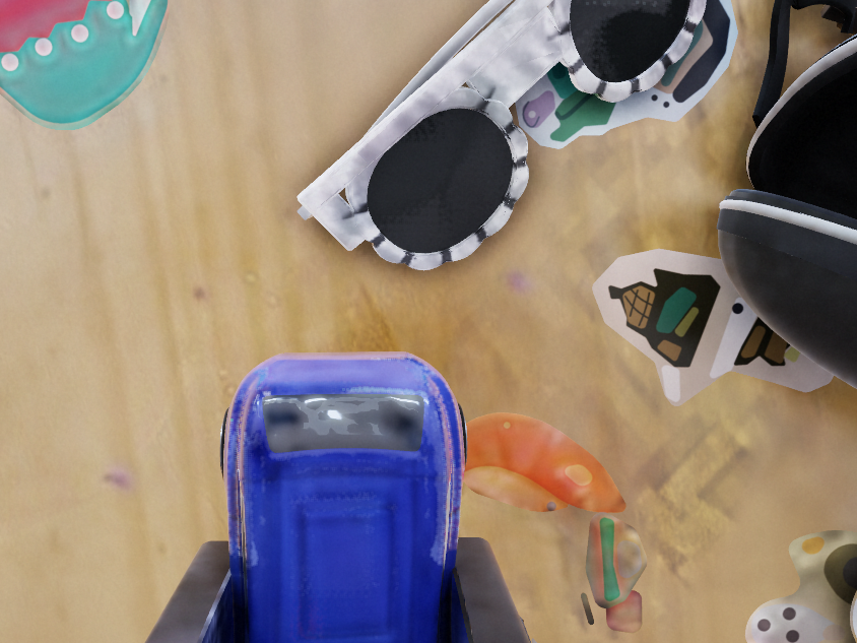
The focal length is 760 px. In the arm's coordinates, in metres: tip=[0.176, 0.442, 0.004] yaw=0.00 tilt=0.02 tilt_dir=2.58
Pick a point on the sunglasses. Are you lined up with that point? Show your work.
Sunglasses: at (391, 178)
Where the gripper would land: (365, 446)
Offset right in the picture ≈ 0.007 m
Offset up in the picture ≈ 0.070 m
Picture right, in the arm's axes = (cos(yaw), sin(yaw)) = (cos(0.00), sin(0.00)) = (1.000, 0.000)
Picture up, in the arm's axes = (-sin(yaw), cos(yaw)) = (0.000, 1.000)
Move = offset right × picture right + offset up × picture up = 0.007 × (1.000, 0.000) + 0.070 × (0.000, 1.000) = (0.007, 0.070) m
Target = tip + move = (0.176, 0.442) + (0.007, 0.070) = (0.183, 0.512) m
Length of the move = √(0.007² + 0.070²) = 0.070 m
Lined up (within 0.02 m)? 0.070 ≥ 0.02, so no
